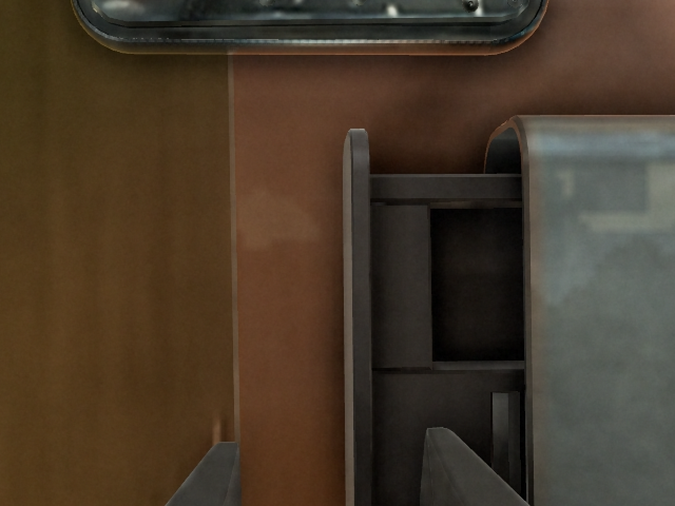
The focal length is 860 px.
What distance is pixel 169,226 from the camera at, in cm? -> 14.1 centimetres
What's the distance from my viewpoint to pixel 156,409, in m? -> 0.140 metres
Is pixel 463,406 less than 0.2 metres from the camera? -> yes
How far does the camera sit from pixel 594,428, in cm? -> 11.3 centimetres
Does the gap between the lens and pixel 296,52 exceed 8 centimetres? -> yes
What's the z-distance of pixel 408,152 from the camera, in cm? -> 14.1 centimetres
